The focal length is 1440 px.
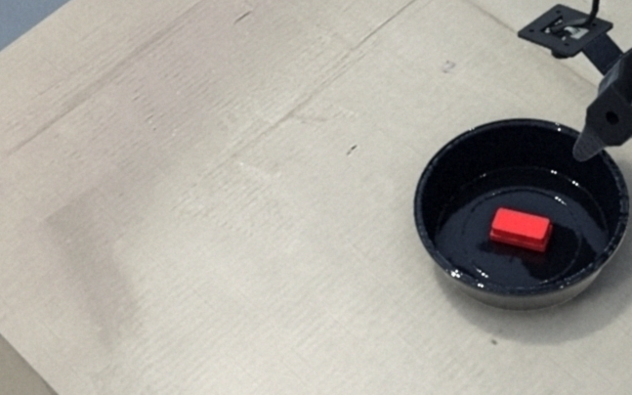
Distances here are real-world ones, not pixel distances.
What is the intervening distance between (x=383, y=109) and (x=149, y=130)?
178 mm

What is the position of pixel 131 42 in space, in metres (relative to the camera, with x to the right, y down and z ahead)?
(-0.147, -0.123, 1.147)

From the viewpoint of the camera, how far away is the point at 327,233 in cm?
101.8

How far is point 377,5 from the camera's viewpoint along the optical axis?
3.726ft

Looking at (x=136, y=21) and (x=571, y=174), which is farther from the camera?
(x=136, y=21)

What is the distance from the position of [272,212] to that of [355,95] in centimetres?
11.9

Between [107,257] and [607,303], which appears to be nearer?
[607,303]

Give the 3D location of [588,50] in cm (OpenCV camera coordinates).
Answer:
(16.9, -9.1, 89.4)

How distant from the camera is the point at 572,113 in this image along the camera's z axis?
105.0cm

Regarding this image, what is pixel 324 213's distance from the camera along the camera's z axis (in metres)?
1.028

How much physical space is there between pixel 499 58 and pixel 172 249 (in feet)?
0.943

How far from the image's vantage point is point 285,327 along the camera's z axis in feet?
3.210

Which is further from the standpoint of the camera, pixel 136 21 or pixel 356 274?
pixel 136 21

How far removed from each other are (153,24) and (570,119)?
1.127 ft

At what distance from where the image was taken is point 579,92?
1.061 meters

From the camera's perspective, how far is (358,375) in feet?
3.116

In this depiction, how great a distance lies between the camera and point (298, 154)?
41.78 inches
